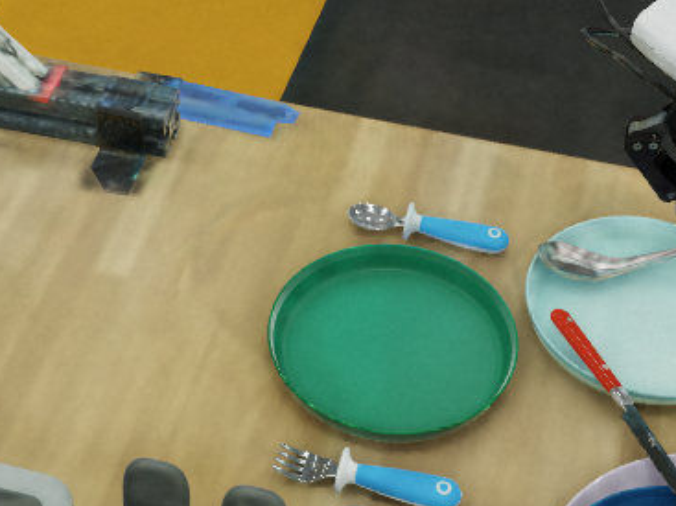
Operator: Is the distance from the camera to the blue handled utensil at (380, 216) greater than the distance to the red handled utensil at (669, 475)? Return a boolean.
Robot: True
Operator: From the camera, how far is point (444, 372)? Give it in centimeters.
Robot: 96.3 centimeters.
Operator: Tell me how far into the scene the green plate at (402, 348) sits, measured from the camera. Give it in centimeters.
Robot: Roughly 97.7 centimeters.
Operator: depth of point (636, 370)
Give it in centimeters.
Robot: Looks like 97.2 centimeters.
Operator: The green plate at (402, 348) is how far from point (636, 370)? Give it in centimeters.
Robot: Roughly 17.4 centimeters in a straight line.
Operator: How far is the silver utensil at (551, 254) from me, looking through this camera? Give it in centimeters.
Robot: 103.4 centimeters.
